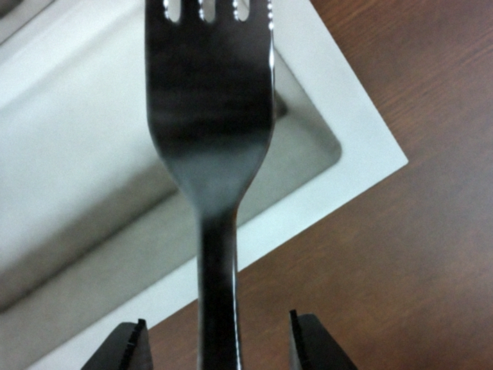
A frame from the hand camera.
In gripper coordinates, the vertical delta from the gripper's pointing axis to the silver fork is 4 cm up.
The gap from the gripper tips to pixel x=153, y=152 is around 16 cm.
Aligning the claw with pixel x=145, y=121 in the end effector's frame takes 3 cm left and 2 cm down.
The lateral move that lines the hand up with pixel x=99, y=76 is 5 cm left.
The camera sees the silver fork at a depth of 11 cm.
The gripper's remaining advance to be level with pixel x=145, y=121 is 15 cm.
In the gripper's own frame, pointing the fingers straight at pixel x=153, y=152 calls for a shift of 3 cm left and 3 cm down.
